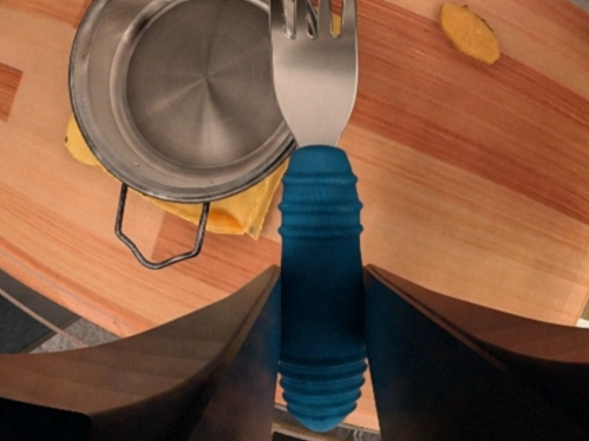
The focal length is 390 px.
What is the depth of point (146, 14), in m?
0.16
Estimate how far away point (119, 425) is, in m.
0.01
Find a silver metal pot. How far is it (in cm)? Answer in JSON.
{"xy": [191, 34], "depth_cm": 15.9}
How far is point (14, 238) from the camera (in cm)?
17.3
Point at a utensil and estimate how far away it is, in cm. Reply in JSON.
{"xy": [314, 377], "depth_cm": 9.0}
